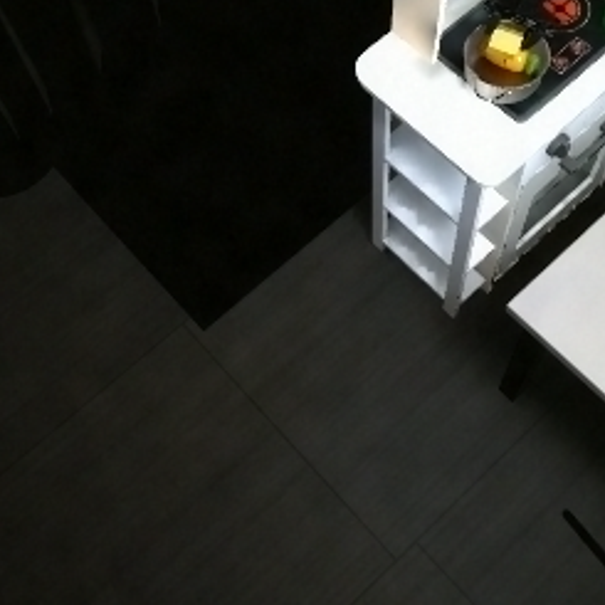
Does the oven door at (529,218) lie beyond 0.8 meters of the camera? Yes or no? Yes
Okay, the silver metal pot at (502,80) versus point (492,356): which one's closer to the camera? The nearer one is the silver metal pot at (502,80).
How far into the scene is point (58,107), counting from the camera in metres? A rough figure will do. I'd estimate 2.1 meters.
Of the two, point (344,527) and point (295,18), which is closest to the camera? Point (344,527) is closer to the camera.
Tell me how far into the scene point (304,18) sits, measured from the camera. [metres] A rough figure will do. It's about 2.1 meters away.
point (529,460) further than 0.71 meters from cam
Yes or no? Yes
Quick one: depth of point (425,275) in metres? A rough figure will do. It's 1.8 meters away.
